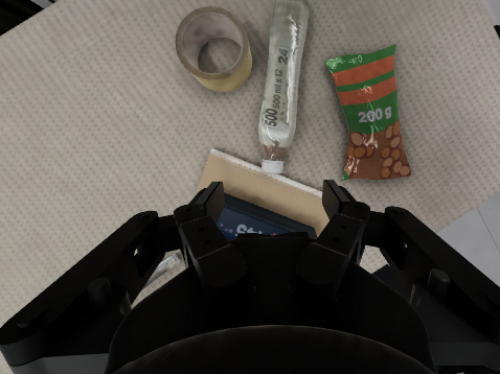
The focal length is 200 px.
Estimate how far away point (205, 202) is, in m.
0.11
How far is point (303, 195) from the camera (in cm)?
29.9
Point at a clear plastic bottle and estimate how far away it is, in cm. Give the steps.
Location: (281, 110)
Opposite edges: (266, 74), (299, 78)
Size in pixels = sqrt((299 - 266)^2 + (78 - 74)^2) = 33 px
Real size ≈ 4.3 cm
Distance from the camera = focal length * real size / size in pixels = 200 * 4.3 / 33 = 26.1 cm
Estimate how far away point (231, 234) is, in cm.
25.7
